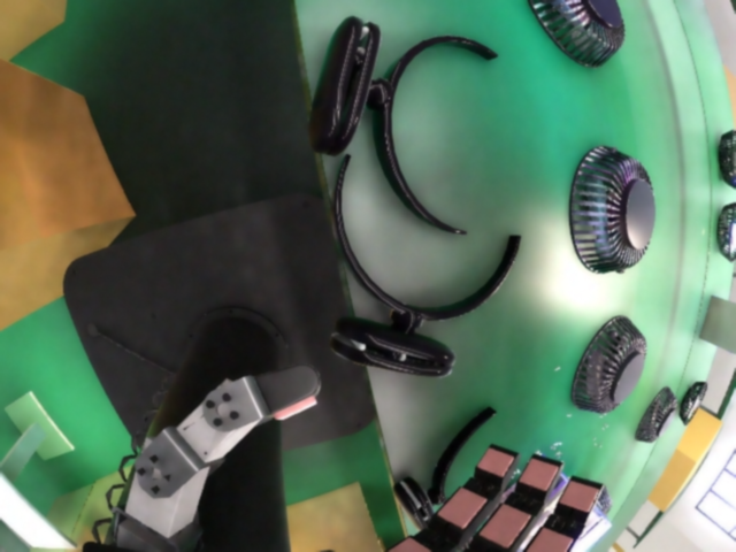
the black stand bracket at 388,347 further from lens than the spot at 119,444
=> No
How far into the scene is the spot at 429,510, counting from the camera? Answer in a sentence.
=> The picture puts the spot at 429,510 at a depth of 26.4 centimeters.
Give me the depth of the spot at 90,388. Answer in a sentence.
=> From where the picture was taken, the spot at 90,388 is about 85.6 centimeters away.
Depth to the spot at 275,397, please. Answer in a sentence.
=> In this image, the depth of the spot at 275,397 is roughly 12.9 centimeters.
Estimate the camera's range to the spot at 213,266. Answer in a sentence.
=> The picture puts the spot at 213,266 at a depth of 51.7 centimeters.
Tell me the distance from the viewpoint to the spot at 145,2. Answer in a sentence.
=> The spot at 145,2 appears at a camera distance of 60.7 centimeters.
